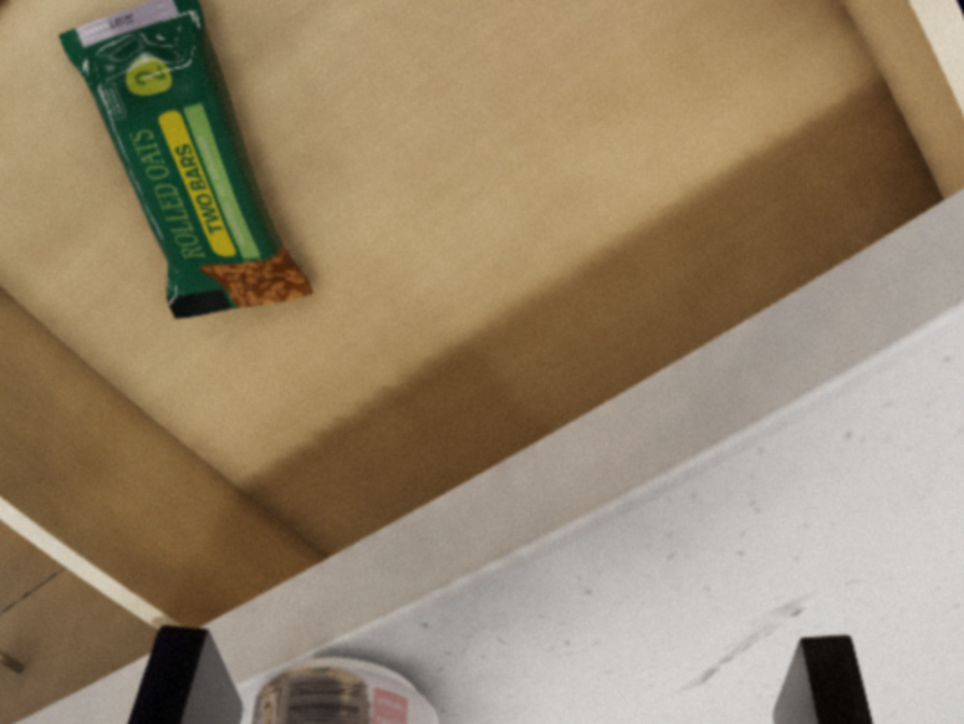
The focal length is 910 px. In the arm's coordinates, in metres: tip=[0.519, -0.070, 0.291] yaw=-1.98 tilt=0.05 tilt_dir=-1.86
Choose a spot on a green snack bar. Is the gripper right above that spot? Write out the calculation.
Green snack bar: pixel (197, 226)
Spot straight below the gripper: (493, 69)
Offset right in the picture ≈ -0.110 m
Offset up in the picture ≈ -0.046 m
Picture right, in the arm's axes = (cos(yaw), sin(yaw)) = (cos(-1.98), sin(-1.98)) = (-0.398, -0.917)
Picture up, in the arm's axes = (-sin(yaw), cos(yaw)) = (0.917, -0.398)
Move = offset right × picture right + offset up × picture up = -0.110 × (-0.398, -0.917) + (-0.046) × (0.917, -0.398) = (0.002, 0.119) m
Goal = tip + move = (0.519, -0.070) + (0.002, 0.119) = (0.521, 0.049) m
Length of the move = √(0.002² + 0.119²) = 0.119 m
Lined up (within 0.02 m)? 0.119 ≥ 0.02, so no
